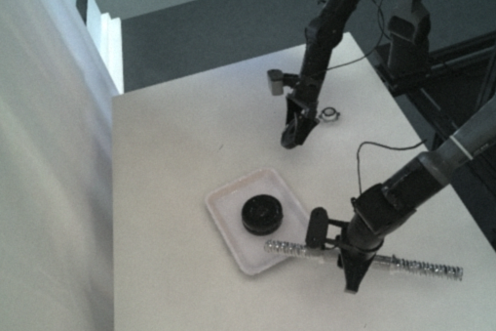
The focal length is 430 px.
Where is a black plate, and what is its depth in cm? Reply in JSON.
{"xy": [273, 212], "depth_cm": 97.3}
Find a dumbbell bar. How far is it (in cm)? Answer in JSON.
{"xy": [431, 271], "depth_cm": 76.1}
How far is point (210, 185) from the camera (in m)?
1.10
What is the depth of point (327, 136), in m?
1.14
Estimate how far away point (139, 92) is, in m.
1.38
